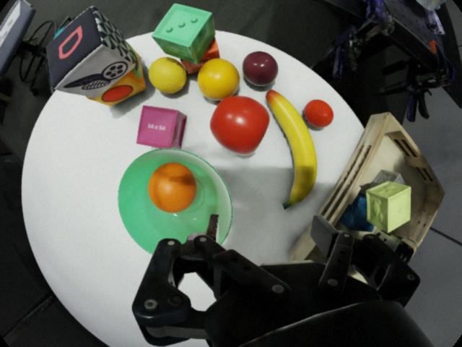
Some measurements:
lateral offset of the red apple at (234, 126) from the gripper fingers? left by 2.5 cm
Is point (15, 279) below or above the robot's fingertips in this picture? below
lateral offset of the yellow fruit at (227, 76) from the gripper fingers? left by 3.5 cm
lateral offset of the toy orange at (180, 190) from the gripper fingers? left by 9.4 cm
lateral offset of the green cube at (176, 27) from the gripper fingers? left by 9.2 cm
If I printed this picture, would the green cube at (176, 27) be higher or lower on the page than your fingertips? higher
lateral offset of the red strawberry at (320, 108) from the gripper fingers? right by 9.6 cm
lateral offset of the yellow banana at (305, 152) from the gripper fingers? right by 7.7 cm
